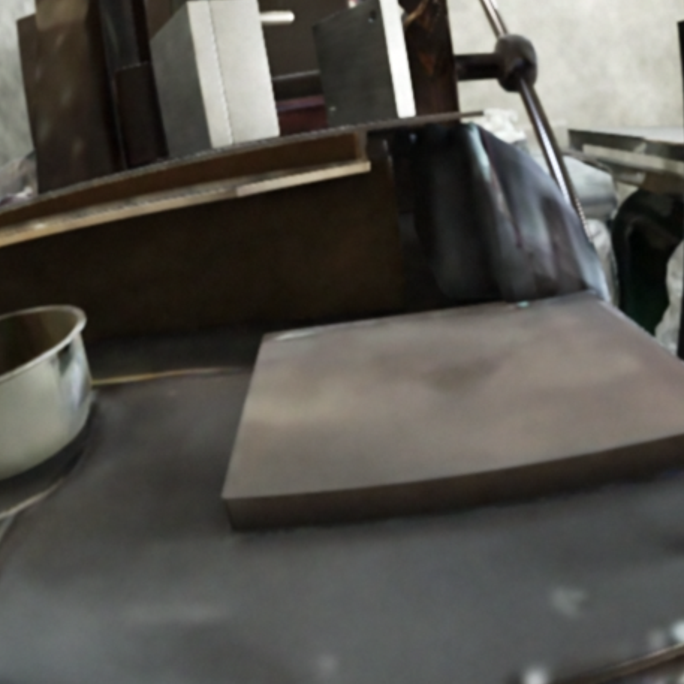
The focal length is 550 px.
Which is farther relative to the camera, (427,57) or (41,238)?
(427,57)

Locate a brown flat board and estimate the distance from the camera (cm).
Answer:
(400, 449), 15.4 cm

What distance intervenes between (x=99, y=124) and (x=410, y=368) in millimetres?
466

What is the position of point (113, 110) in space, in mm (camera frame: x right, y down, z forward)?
(-233, -233, 493)

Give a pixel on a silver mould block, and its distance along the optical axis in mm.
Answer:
[217,45], 282 mm

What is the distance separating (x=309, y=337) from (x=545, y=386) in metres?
0.107

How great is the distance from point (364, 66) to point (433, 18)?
0.141m

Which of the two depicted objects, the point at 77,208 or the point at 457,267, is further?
the point at 77,208

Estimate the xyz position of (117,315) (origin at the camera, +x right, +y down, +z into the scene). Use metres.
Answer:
(-0.130, -0.015, 0.302)

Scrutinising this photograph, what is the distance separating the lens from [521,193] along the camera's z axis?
248mm

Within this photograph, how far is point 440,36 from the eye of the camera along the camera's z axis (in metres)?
0.461

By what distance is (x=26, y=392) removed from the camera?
0.171 m

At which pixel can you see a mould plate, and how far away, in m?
[352,63], 0.380 m

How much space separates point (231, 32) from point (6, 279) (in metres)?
0.202

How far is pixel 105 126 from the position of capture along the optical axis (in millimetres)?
499

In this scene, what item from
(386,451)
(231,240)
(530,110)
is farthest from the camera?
(530,110)

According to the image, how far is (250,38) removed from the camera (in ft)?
0.954

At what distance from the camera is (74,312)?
0.218 metres

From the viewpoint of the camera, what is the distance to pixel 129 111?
0.517 metres

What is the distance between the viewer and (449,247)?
0.837 ft
